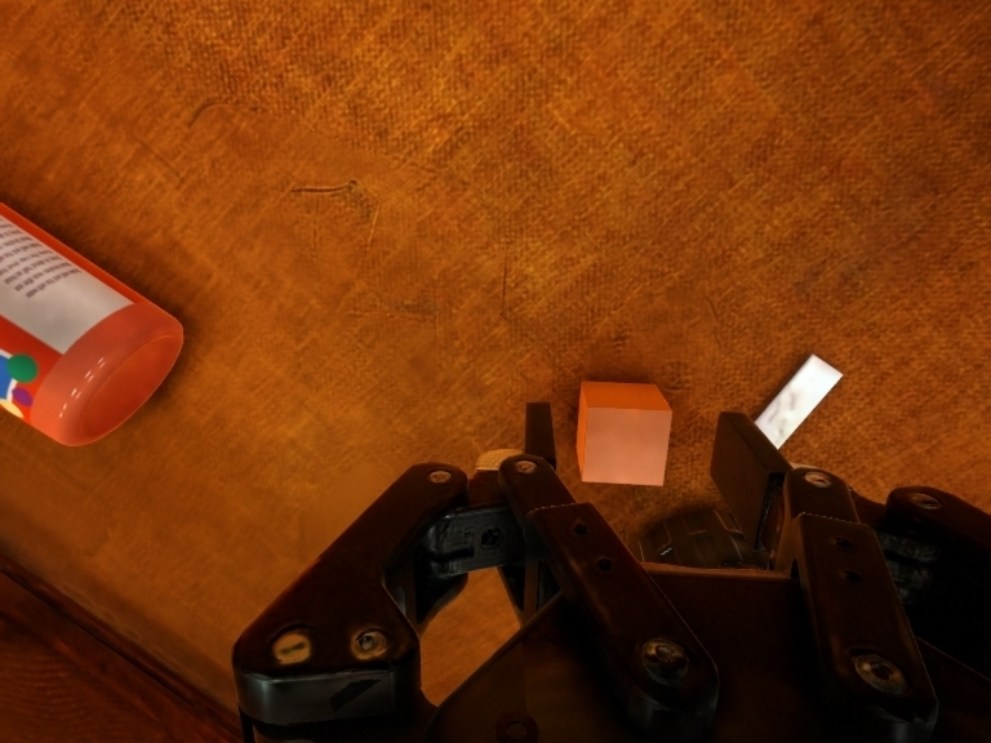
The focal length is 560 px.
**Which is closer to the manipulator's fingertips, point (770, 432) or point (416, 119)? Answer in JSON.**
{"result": "point (770, 432)"}

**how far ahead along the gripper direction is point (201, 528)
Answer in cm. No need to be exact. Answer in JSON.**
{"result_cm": 3}

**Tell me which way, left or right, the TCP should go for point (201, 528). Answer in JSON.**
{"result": "left"}

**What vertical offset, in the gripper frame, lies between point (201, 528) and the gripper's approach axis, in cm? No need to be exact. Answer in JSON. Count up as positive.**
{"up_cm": -6}

